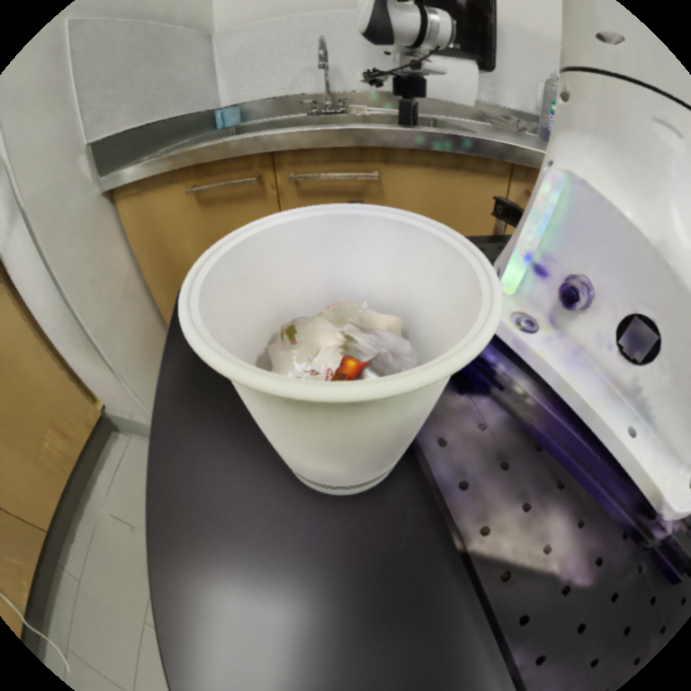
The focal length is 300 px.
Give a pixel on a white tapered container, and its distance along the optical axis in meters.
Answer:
[224,320], 0.097 meters

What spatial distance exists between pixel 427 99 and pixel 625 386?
1233 mm

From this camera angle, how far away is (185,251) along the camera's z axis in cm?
65.9

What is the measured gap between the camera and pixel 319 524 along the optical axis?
0.417 ft

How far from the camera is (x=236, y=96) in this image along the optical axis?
889 mm

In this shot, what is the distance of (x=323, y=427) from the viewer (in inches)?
2.84

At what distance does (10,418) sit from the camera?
45.0 cm

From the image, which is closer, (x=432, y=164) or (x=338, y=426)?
(x=338, y=426)

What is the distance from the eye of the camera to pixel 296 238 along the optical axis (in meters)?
0.12

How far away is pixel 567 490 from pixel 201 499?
0.19 m

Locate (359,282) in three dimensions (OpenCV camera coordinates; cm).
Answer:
(0.6, -2.8, 13.2)

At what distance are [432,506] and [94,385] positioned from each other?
1075mm

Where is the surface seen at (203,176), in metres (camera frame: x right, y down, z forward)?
(-0.298, -0.355, 0.520)

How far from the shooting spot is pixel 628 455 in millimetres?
82

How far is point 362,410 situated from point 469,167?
57.6 cm

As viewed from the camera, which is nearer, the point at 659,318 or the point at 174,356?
the point at 659,318

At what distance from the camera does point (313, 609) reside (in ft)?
0.32

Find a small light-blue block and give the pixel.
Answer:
(227, 118)

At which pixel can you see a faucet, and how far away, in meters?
(322, 52), 0.600 meters
